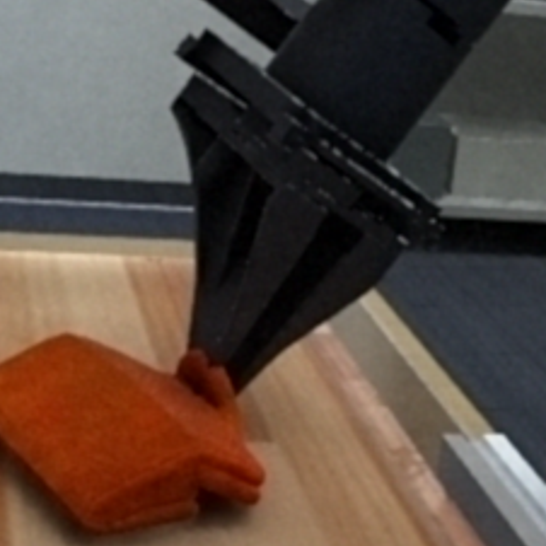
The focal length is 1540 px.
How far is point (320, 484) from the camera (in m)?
0.522
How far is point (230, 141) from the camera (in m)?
0.547
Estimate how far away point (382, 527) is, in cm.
49.5
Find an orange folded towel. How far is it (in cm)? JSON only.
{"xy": [61, 419], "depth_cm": 49.5}
